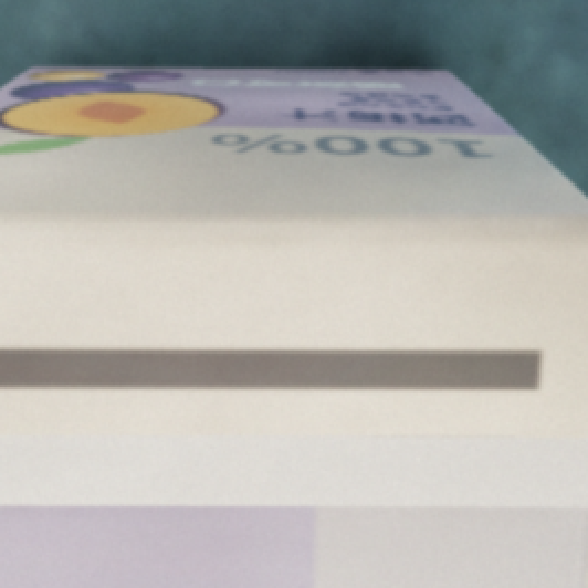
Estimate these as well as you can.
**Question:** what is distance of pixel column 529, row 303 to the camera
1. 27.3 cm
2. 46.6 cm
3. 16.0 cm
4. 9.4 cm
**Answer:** 4. 9.4 cm

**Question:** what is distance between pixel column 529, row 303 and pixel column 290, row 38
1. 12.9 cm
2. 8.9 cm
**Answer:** 2. 8.9 cm

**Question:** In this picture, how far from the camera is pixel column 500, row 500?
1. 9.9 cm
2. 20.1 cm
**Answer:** 1. 9.9 cm

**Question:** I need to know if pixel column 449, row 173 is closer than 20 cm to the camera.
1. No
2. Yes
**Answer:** 2. Yes

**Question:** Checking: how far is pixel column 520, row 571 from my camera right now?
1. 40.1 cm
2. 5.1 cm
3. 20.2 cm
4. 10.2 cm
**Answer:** 4. 10.2 cm

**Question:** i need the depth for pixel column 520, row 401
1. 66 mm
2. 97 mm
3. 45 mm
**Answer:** 2. 97 mm

